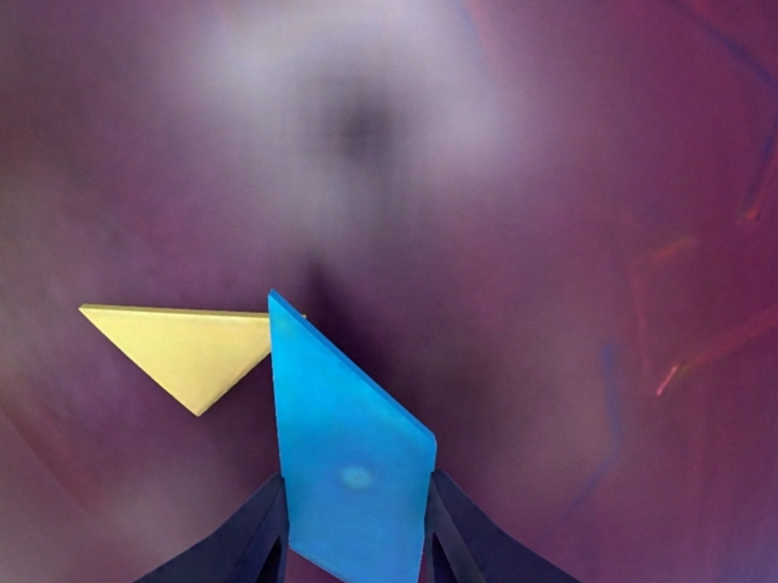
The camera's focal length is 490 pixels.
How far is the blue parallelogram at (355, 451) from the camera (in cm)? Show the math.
Real span ≈ 3.3 cm
Edge pixels: (280, 458), (436, 445)
Span in the image = √((436 − 280)² + (458 − 445)²) = 157 px
Distance from the camera = focal length × real span / span in the image = 490 × 3.3 / 157 = 10.3 cm
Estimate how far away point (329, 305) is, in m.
0.129
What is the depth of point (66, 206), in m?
0.119
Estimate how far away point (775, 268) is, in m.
0.125
